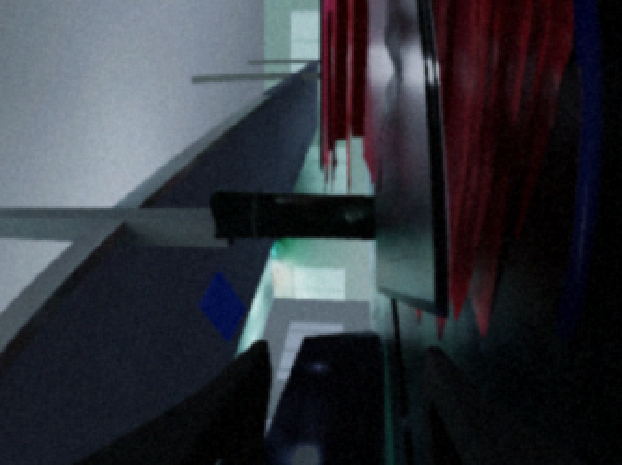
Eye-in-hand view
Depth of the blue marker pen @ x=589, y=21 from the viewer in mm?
Roughly 119 millimeters

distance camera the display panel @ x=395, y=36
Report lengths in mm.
Roughly 161 millimeters

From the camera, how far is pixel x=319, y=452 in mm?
Roughly 908 millimeters

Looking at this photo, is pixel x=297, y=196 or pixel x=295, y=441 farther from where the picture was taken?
Pixel x=295, y=441

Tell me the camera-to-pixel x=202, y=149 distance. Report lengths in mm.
Roughly 847 millimeters

